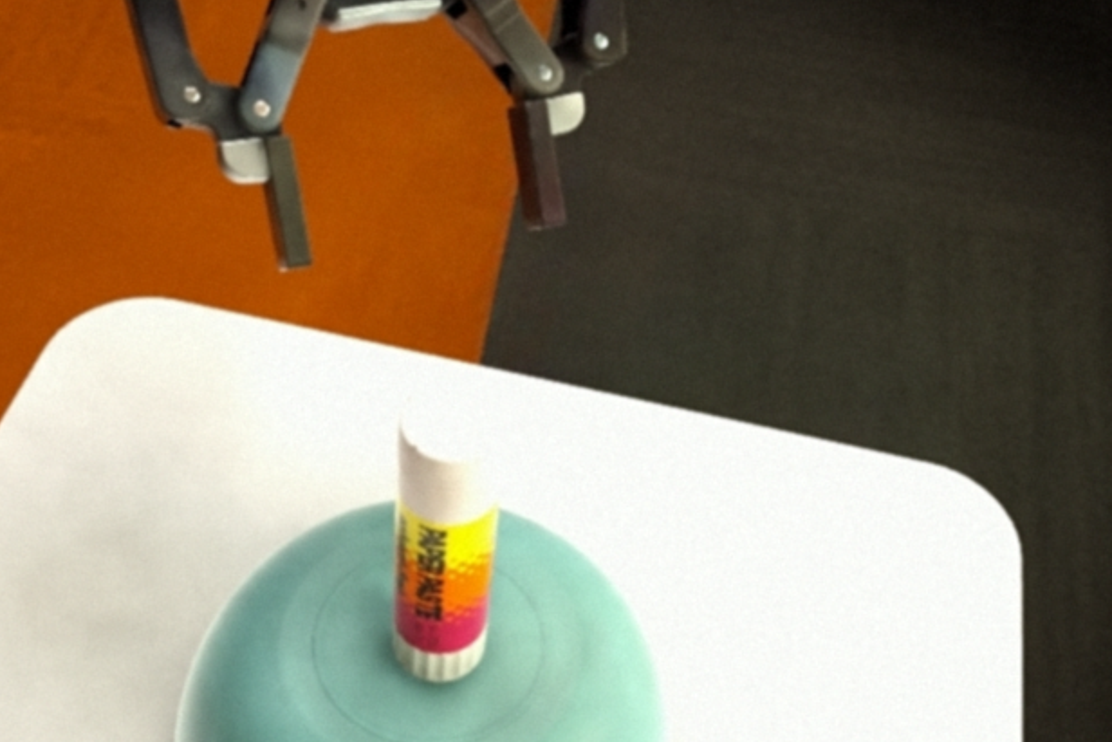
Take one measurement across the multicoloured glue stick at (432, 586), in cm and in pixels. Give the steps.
Actual size ≈ 2.9 cm
Opposite edges: (393, 585), (490, 588)
Size in pixels = √((490 − 393)² + (588 − 585)²) = 97 px
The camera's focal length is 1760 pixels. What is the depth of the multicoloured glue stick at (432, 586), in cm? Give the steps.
Depth = focal length × actual size / size in pixels = 1760 × 2.9 / 97 = 52.6 cm
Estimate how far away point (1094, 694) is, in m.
1.421
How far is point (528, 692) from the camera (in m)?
0.557
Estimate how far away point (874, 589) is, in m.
0.686
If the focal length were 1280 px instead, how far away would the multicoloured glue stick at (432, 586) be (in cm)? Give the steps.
Depth = focal length × actual size / size in pixels = 1280 × 2.9 / 97 = 38.3 cm
